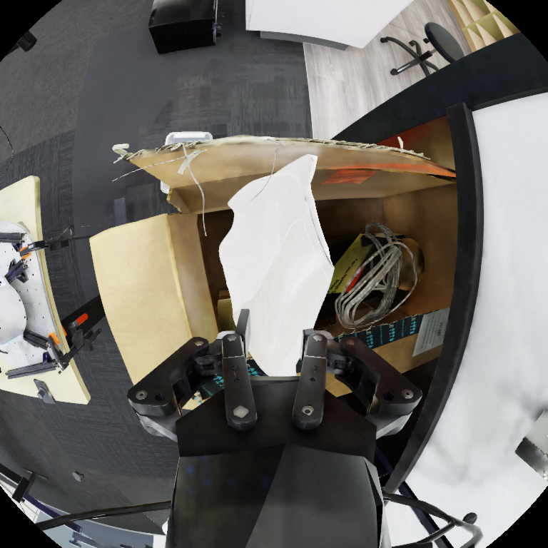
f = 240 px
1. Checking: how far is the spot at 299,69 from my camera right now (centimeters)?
113.2 cm.
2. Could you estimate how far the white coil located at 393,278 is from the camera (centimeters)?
32.4 cm.
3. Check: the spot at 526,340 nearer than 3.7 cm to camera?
No.
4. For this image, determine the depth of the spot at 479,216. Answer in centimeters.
10.0 cm.
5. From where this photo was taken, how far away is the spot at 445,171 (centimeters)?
13.2 cm.
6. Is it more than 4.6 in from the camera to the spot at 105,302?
Yes.
